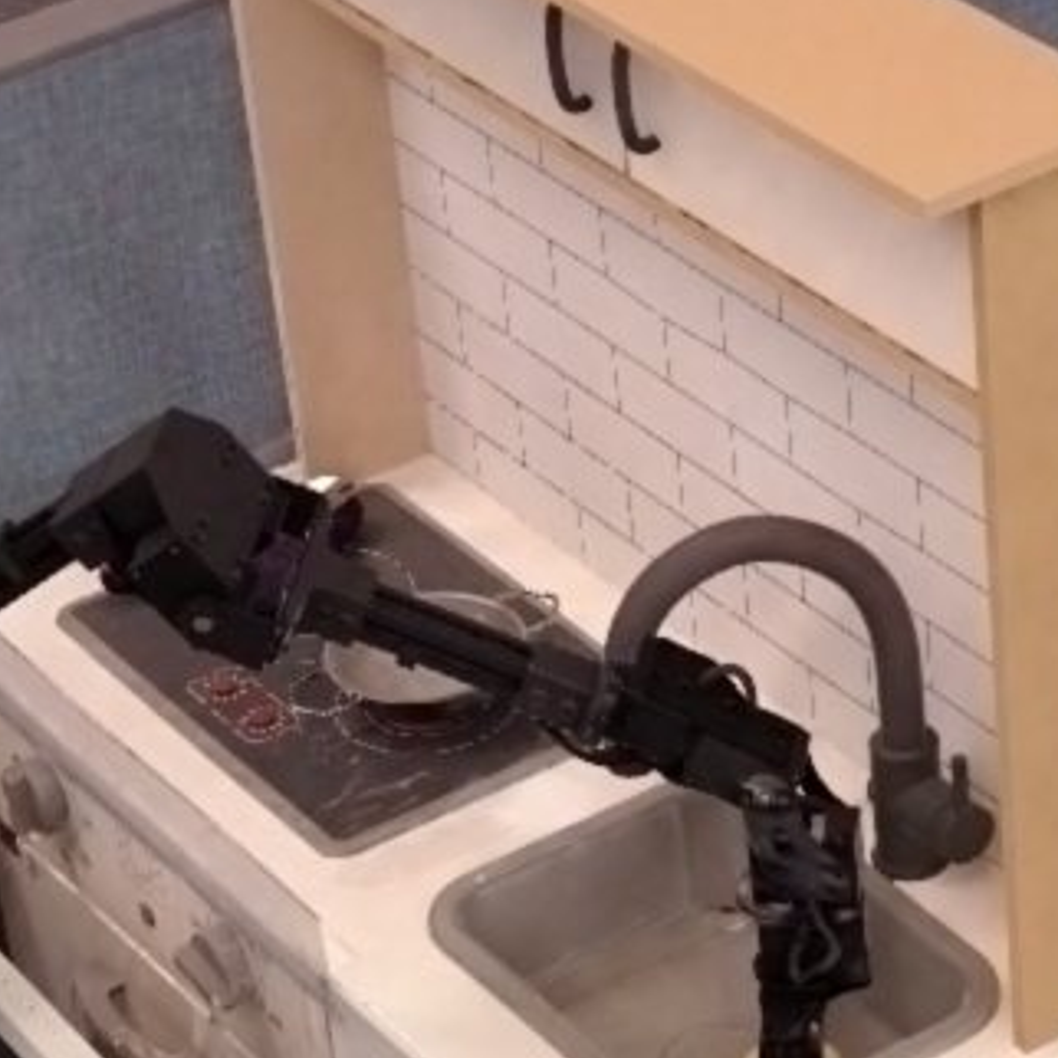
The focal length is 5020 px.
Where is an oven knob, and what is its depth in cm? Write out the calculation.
Position in the image: (231, 980)
Edge pixels: (194, 936), (248, 1002)
Size in pixels = √((248 - 194)² + (1002 - 936)²) = 85 px
Actual size ≈ 4.1 cm
Depth = focal length · actual size / size in pixels = 5020 · 4.1 / 85 = 242.1 cm
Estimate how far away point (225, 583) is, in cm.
208.3
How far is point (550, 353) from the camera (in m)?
2.467
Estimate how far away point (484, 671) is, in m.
2.136
